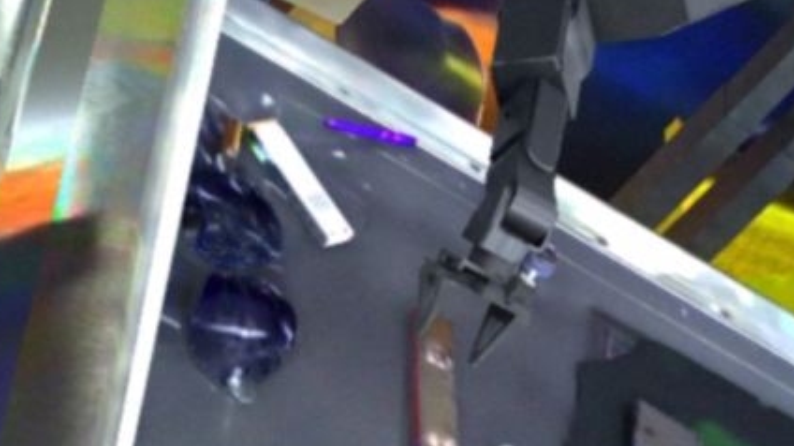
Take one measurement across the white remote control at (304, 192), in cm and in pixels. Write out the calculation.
Physical span ≈ 17.6 cm
Edges: (255, 121), (339, 243)
Span in pixels = √((339 - 255)² + (243 - 121)²) = 148 px
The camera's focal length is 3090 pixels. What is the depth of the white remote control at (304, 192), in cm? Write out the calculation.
Depth = focal length · physical span / span in pixels = 3090 · 17.6 / 148 = 367.5 cm
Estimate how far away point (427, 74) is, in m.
4.836
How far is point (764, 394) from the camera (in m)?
3.888
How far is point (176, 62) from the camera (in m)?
3.357
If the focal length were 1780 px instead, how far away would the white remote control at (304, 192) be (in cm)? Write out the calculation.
Depth = focal length · physical span / span in pixels = 1780 · 17.6 / 148 = 211.7 cm
